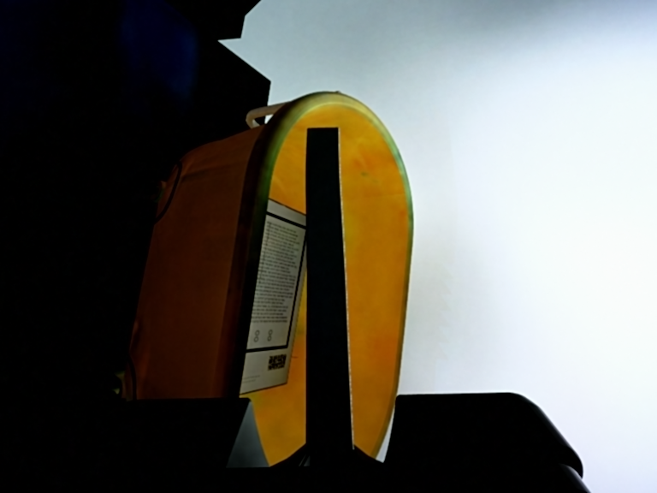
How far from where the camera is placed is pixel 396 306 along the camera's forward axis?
1.056 ft

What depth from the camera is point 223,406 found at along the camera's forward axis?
0.148 ft

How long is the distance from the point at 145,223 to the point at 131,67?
0.368 feet

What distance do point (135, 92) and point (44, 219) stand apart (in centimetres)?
10.8

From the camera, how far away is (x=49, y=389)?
0.682 feet

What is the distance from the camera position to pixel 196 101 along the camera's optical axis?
0.278m

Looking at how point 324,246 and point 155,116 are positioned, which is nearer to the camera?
point 324,246

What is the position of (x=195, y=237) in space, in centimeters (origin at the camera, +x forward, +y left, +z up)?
(19.4, 7.9, 0.5)

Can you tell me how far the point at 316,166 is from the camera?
0.538 ft

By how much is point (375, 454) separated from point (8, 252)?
0.980 ft

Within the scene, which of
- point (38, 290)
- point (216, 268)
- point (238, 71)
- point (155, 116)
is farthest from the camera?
point (238, 71)

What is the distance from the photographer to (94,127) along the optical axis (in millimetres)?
219

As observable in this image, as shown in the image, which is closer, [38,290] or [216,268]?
[216,268]

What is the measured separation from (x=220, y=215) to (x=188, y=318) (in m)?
0.062

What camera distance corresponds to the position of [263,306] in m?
0.298

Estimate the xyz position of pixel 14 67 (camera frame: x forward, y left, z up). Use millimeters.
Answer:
(187, 178, 102)

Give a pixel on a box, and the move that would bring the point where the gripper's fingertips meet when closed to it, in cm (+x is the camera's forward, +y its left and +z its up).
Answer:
[331,447], offset (-2.4, -0.1, 1.6)

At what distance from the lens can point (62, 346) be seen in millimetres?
213
